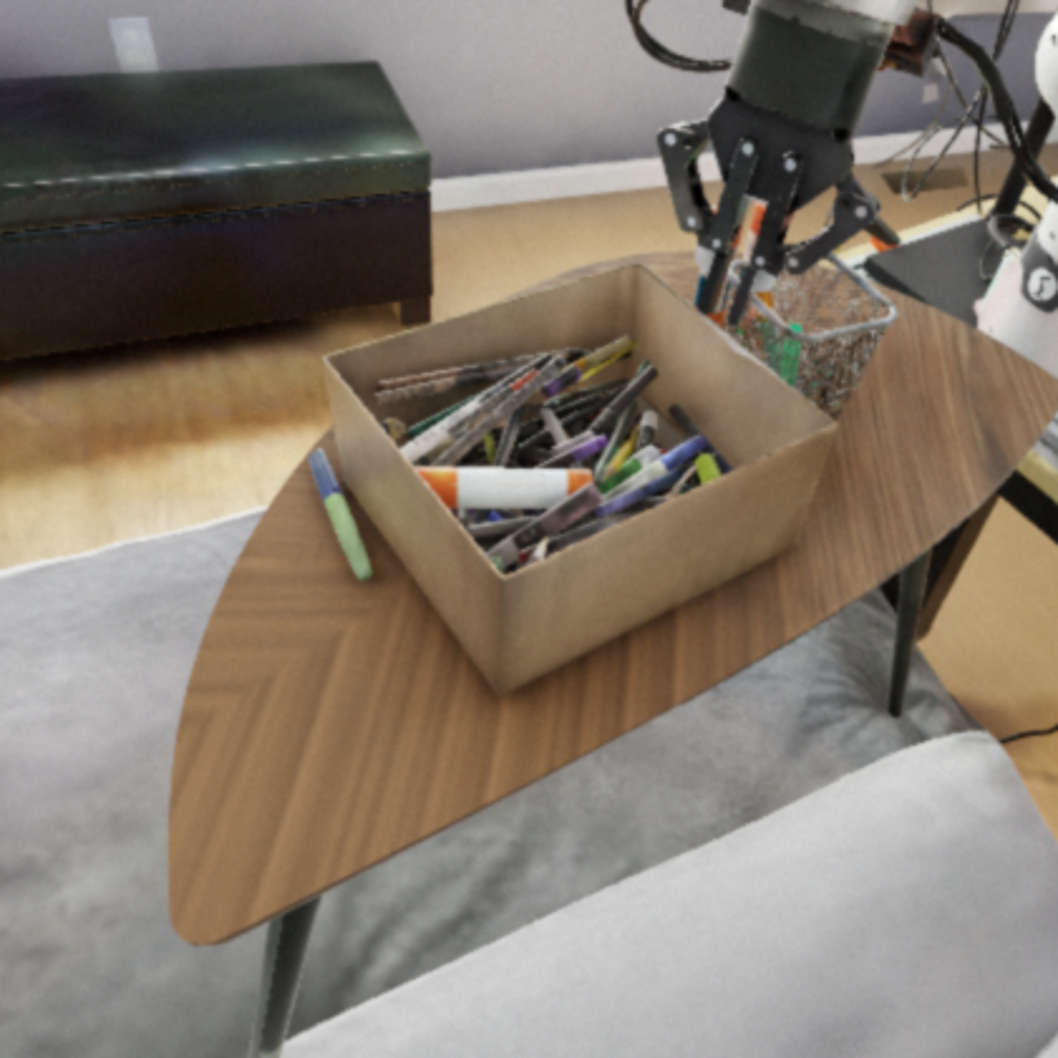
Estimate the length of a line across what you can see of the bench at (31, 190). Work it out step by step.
Real size ≈ 53.0 cm
Edges: (26, 78), (40, 355)
Apparent size = √((40 - 26)² + (355 - 78)²) = 277 px
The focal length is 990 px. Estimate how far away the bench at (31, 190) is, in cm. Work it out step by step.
Depth = focal length × real size / apparent size = 990 × 53.0 / 277 = 189.4 cm
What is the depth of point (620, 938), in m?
0.784
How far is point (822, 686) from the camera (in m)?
1.164
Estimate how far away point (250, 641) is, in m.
0.558
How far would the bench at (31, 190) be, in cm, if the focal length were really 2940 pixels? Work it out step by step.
Depth = focal length × real size / apparent size = 2940 × 53.0 / 277 = 562.5 cm
